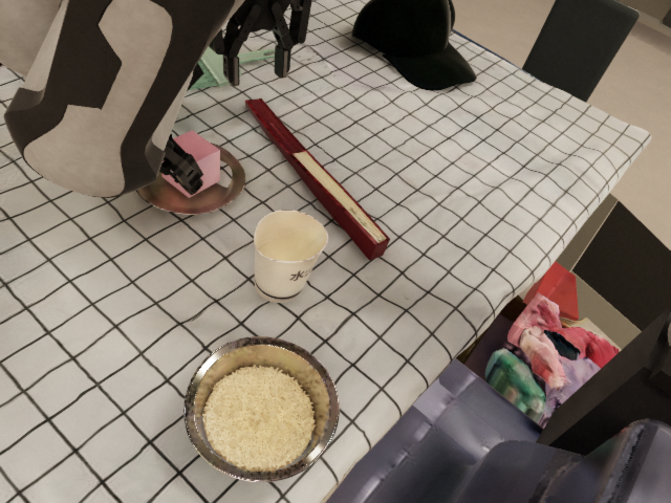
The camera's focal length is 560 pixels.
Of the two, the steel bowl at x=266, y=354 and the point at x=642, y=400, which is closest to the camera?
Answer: the steel bowl at x=266, y=354
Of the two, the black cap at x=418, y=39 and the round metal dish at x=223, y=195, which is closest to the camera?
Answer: the round metal dish
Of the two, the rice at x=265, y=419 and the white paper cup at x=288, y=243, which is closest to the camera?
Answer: the rice
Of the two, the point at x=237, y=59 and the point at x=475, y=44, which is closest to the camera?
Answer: the point at x=237, y=59
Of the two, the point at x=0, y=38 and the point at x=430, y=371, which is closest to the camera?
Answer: the point at x=0, y=38
